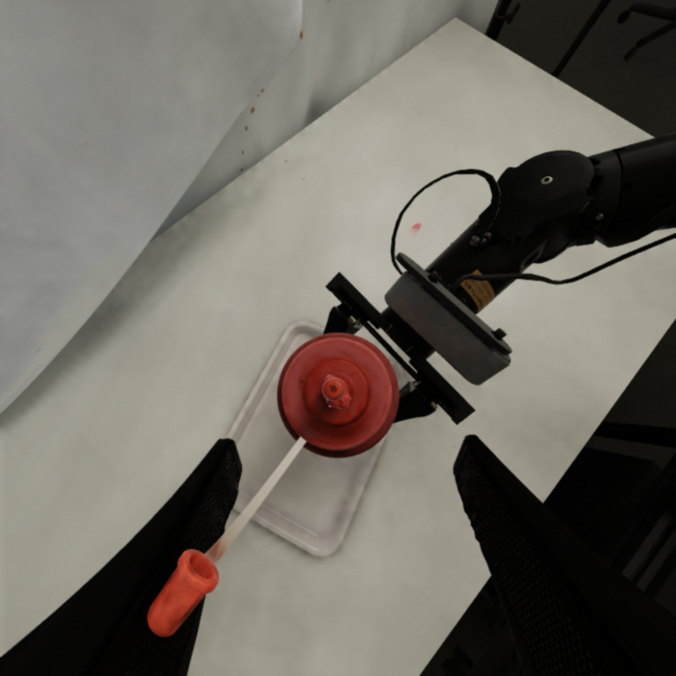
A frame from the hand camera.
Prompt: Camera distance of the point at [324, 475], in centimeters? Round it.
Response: 32 cm.

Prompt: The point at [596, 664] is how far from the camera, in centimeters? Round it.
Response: 5 cm.

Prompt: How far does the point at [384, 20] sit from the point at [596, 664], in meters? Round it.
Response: 0.74 m.

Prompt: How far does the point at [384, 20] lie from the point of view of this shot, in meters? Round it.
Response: 0.43 m.

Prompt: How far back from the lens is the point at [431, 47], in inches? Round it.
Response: 21 in.

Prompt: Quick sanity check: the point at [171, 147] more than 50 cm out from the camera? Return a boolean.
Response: False

